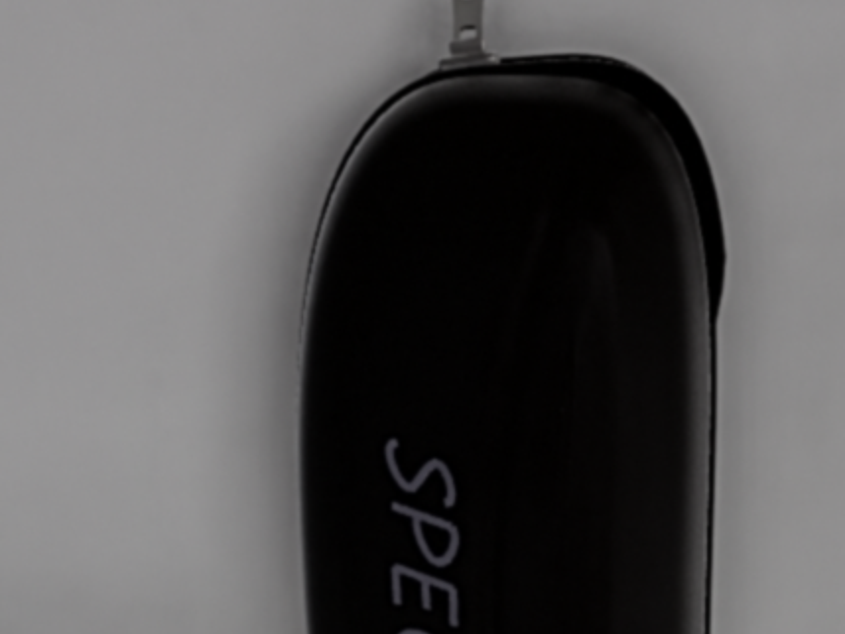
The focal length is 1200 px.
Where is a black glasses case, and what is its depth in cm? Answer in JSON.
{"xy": [584, 282], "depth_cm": 17.0}
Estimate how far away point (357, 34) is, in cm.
21.8
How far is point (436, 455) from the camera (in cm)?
18.3
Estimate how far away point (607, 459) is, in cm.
17.7
